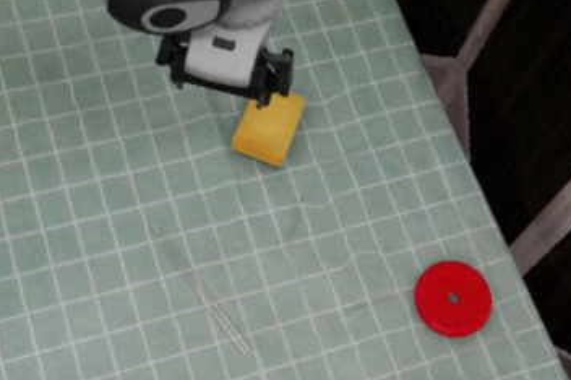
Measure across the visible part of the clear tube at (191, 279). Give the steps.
Physical span ≈ 19.1 cm
Edges: (150, 224), (247, 352)
Apparent span = √((247 - 150)² + (352 - 224)²) = 161 px
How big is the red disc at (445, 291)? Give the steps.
Physical span ≈ 9.7 cm
Edges: (425, 271), (481, 327)
Apparent span = √((481 - 425)² + (327 - 271)²) = 79 px
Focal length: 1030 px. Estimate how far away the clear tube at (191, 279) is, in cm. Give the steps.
Depth = focal length · physical span / apparent span = 1030 · 19.1 / 161 = 122.2 cm
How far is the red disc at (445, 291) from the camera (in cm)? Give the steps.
Depth = focal length · physical span / apparent span = 1030 · 9.7 / 79 = 126.5 cm
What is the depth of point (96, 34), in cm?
132.4
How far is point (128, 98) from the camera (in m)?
1.30
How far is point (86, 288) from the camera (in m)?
1.19
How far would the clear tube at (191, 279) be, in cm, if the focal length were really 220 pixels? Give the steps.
Depth = focal length · physical span / apparent span = 220 · 19.1 / 161 = 26.1 cm
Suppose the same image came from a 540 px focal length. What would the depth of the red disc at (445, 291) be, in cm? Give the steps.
Depth = focal length · physical span / apparent span = 540 · 9.7 / 79 = 66.3 cm
